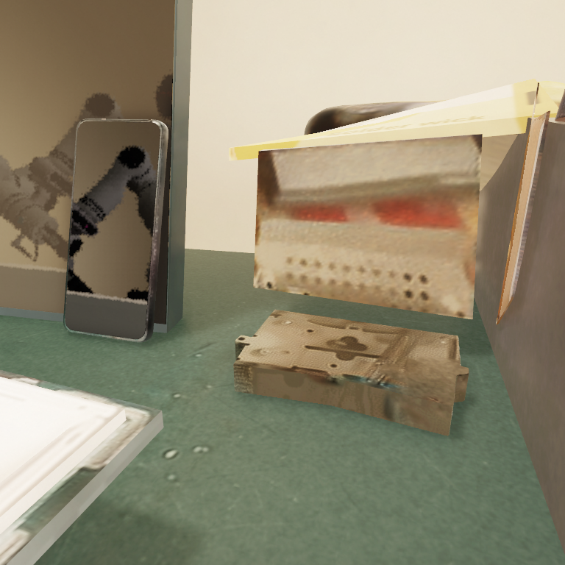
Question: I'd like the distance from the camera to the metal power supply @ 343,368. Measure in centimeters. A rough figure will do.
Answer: 28 cm

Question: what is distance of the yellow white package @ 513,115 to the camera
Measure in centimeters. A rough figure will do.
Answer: 31 cm

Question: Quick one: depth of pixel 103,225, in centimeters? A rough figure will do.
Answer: 35 cm

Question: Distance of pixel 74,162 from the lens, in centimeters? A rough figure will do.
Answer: 36 cm

